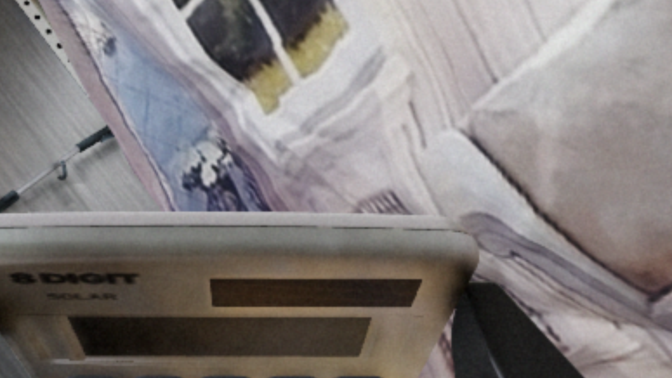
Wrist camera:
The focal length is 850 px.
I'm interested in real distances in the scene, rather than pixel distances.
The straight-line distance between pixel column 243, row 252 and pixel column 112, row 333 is 2.9 centimetres.
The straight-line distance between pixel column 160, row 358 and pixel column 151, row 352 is 0.2 centimetres.
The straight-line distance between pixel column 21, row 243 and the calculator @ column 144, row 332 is 2.5 centimetres.
